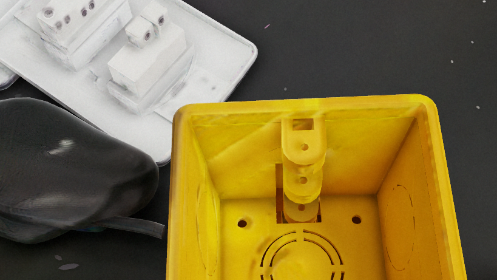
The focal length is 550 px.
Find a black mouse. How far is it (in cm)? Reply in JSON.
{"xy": [77, 176], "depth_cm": 22.4}
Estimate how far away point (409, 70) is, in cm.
27.3
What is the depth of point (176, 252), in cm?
12.8
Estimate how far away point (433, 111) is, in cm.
13.8
